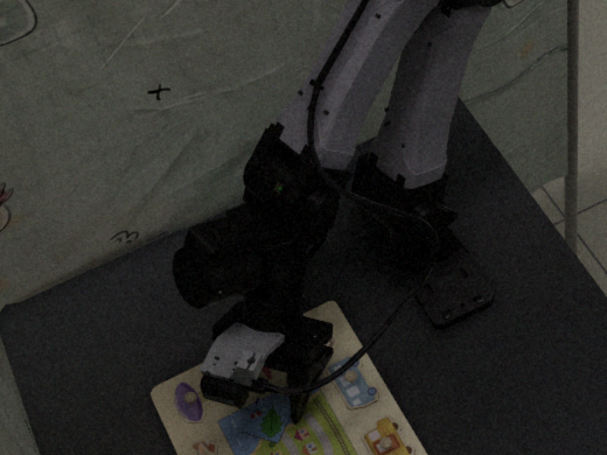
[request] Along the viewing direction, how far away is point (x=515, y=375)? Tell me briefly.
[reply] Point (x=515, y=375) sits about 131 centimeters away.
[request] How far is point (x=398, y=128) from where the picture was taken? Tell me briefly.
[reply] About 125 centimeters.
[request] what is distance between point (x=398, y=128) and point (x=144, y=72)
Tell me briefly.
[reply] I get 26 centimeters.
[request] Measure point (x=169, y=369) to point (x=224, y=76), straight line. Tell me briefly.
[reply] About 31 centimeters apart.
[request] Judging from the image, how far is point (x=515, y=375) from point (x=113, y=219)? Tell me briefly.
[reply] Somewhere around 46 centimeters.
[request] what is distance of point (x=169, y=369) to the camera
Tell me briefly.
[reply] That's 138 centimeters.
